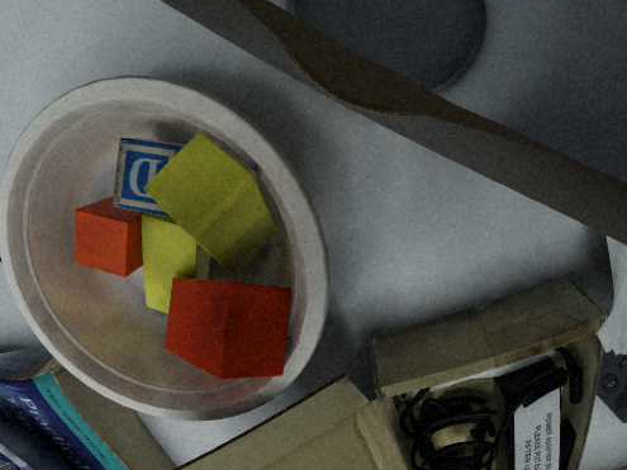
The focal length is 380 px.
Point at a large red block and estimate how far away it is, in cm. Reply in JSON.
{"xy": [237, 311], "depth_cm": 13.4}
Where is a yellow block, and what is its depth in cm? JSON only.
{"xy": [219, 193], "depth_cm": 12.1}
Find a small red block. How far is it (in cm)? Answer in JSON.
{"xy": [114, 254], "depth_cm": 15.7}
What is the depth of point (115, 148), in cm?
16.2
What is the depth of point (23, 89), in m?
0.163
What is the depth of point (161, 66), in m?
0.161
